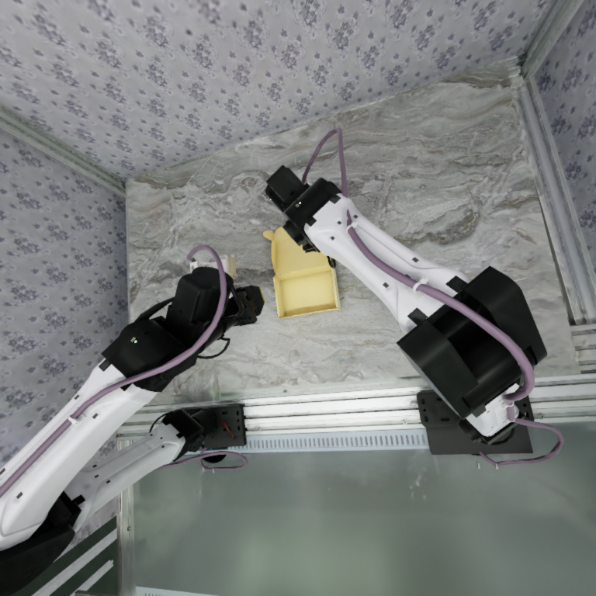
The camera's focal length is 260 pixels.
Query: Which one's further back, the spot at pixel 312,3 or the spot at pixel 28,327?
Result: the spot at pixel 28,327
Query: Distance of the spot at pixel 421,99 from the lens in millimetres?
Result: 650 millimeters
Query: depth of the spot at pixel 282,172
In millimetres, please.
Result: 389 millimeters
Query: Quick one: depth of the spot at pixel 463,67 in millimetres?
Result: 643 millimeters
